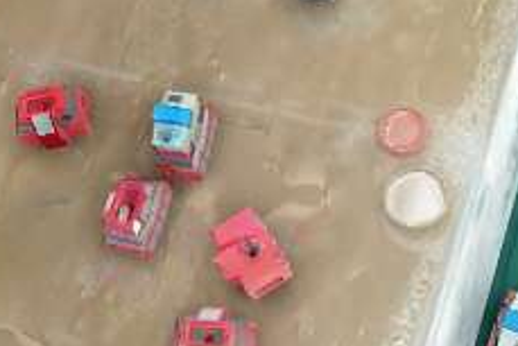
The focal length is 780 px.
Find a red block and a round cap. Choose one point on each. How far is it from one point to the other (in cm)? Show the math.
Red block: at (259, 258), depth ≈ 46.7 cm
Round cap: at (426, 195), depth ≈ 48.7 cm
Gap across the image ≈ 11.2 cm
Depth gap = 48.7 − 46.7 = 2.0 cm
Total distance = √(gap across the image² + depth gap²) = √(11.2² + 2.0²) = 11.4 cm
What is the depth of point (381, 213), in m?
0.492
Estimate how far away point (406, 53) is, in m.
0.520
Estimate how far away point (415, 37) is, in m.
0.522
